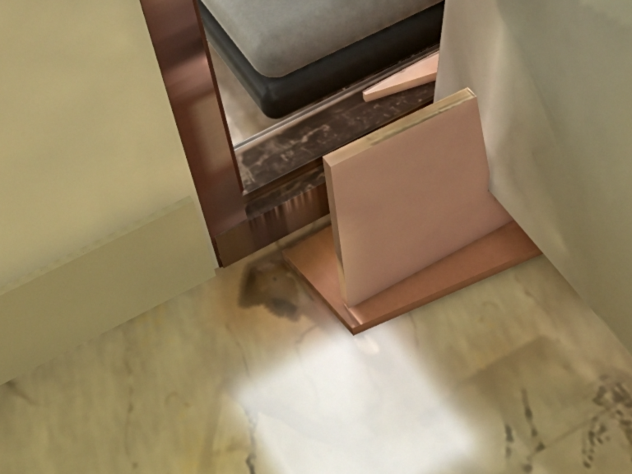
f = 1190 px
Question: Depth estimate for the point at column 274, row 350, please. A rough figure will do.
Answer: 1.6m.

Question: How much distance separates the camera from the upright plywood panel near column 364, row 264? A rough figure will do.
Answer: 1.6m.

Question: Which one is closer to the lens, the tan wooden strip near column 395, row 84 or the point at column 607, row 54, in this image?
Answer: The point at column 607, row 54.

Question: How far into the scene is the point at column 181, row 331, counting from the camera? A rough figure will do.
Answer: 1.7m.

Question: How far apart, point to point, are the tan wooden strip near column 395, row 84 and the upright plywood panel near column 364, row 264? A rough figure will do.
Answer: 0.3m.

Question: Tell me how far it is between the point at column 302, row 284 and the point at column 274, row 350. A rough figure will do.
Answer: 0.1m.

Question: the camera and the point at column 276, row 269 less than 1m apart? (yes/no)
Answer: No.

